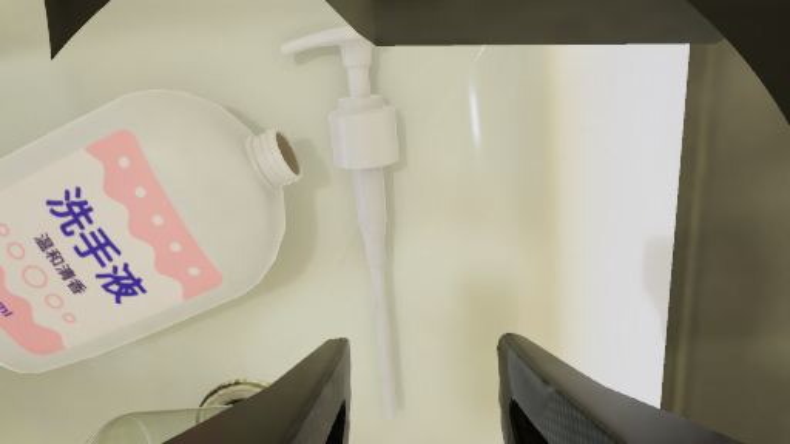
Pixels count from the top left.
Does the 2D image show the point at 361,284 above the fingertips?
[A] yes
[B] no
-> [A] yes
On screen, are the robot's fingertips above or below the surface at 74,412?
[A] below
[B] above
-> [B] above
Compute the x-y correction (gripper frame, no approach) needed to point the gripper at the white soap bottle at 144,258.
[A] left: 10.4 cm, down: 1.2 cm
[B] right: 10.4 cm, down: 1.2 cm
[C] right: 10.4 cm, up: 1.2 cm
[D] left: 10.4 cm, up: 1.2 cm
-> [A] left: 10.4 cm, down: 1.2 cm
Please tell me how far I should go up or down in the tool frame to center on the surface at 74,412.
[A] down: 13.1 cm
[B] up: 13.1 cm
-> [A] down: 13.1 cm
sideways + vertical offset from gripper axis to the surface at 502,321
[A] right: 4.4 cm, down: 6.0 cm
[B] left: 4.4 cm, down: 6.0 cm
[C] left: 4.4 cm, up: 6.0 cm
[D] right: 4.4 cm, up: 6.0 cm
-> [A] right: 4.4 cm, down: 6.0 cm
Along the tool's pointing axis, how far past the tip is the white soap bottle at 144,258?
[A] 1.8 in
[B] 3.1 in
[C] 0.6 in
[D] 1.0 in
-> [B] 3.1 in
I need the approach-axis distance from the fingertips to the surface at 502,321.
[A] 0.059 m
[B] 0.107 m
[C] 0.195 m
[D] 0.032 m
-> [B] 0.107 m
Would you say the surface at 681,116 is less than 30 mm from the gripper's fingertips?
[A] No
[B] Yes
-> [A] No
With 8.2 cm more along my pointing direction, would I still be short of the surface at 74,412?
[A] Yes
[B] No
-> [A] Yes
